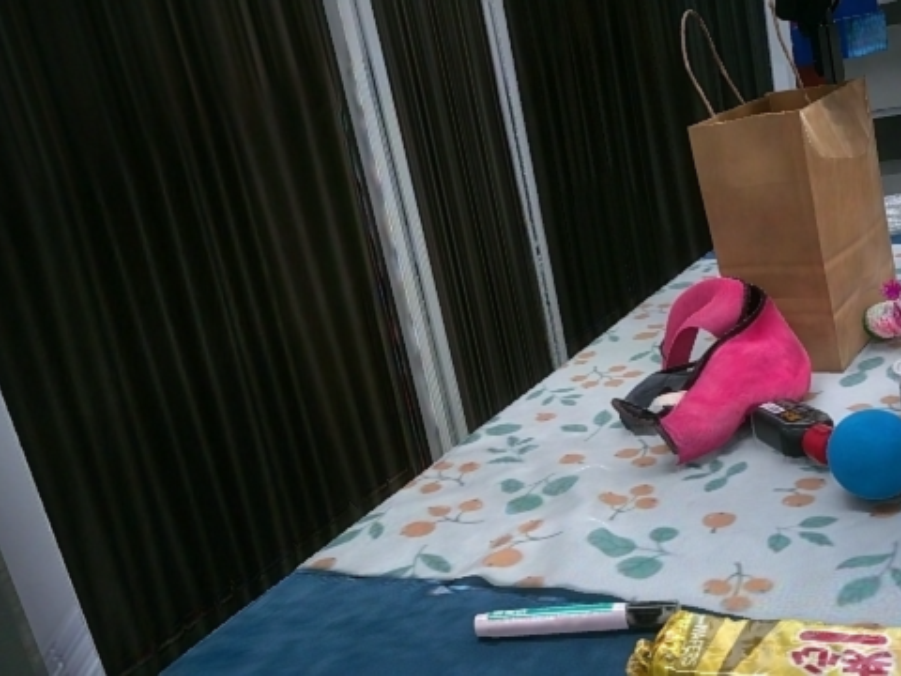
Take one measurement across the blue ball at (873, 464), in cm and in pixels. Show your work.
Actual size ≈ 6.3 cm
Endpoints: (873, 409), (873, 499)
Size in the image = 499 - 409 = 90 px
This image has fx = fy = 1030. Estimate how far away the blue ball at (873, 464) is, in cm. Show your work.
Distance from the camera = focal length · actual size / size in the image = 1030 · 6.3 / 90 = 72.1 cm
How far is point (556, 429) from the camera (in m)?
1.003
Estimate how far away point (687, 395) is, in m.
0.894
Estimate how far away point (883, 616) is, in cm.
60.8
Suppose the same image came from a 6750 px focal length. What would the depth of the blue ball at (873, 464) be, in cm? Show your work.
Distance from the camera = focal length · actual size / size in the image = 6750 · 6.3 / 90 = 472.5 cm
